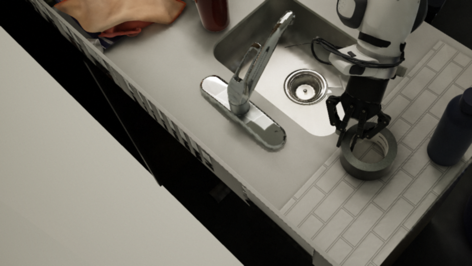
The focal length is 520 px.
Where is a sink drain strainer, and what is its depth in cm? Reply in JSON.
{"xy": [308, 87], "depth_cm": 143.8}
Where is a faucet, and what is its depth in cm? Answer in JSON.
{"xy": [279, 33], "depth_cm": 113.5}
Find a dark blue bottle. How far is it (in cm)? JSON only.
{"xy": [458, 123], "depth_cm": 95.0}
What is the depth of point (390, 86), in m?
1.204
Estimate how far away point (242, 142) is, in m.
1.174
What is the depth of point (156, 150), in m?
1.898
